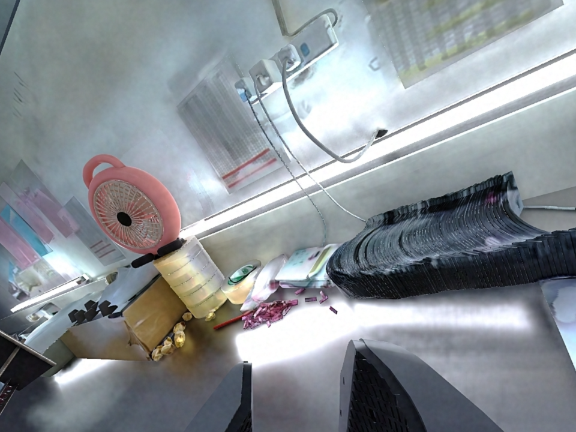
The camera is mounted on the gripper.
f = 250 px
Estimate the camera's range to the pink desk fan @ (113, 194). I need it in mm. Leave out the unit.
602
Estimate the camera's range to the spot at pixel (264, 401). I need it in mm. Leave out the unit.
357
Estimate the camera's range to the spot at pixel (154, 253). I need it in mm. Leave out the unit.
652
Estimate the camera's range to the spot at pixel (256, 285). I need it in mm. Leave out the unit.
576
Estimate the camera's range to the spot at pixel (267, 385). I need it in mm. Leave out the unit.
377
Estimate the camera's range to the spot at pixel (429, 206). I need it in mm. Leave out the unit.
454
